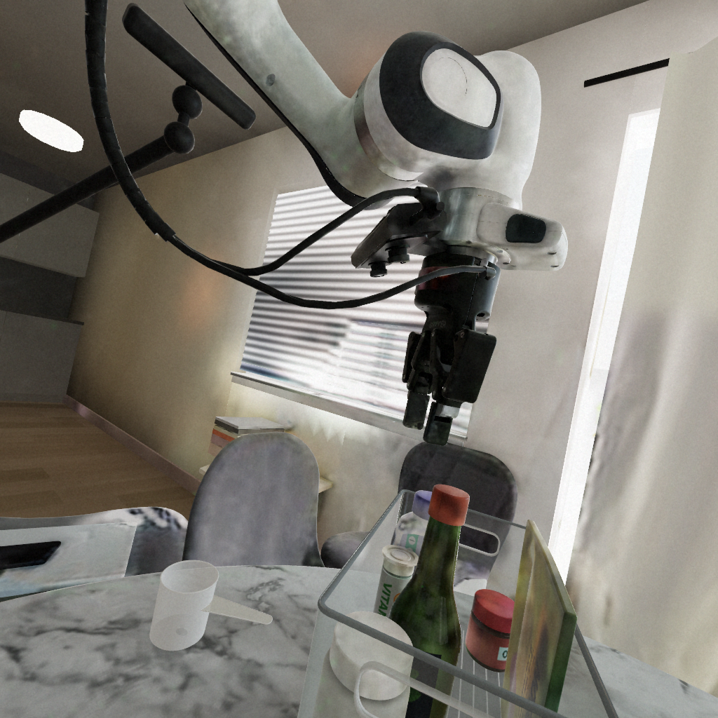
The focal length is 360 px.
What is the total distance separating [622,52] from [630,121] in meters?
0.25

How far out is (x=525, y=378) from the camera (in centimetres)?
129.2

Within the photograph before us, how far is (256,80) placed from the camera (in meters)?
0.33

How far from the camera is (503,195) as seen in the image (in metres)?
0.31

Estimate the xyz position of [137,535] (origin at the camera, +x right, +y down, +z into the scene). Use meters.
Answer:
(-0.581, 0.461, 0.942)

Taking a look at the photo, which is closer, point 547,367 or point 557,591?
point 557,591

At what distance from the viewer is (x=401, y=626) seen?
0.755 ft

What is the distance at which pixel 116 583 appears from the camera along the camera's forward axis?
35.4 centimetres

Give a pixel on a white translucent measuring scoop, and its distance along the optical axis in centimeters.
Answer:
(185,614), 29.2 centimeters

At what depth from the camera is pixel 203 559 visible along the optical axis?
63.0cm

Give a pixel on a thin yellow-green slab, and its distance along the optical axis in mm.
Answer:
[553,639], 184 mm

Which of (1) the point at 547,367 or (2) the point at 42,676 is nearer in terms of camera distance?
(2) the point at 42,676

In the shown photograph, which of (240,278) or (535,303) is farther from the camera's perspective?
(535,303)

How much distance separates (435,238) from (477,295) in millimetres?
63

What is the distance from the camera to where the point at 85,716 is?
23.1cm

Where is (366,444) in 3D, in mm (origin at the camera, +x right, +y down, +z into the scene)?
(33, 390, 1636)

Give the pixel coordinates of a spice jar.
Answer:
(484, 653)

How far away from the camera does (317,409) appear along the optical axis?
1.83m

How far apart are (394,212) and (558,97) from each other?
5.253 ft

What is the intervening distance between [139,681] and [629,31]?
2.03 metres
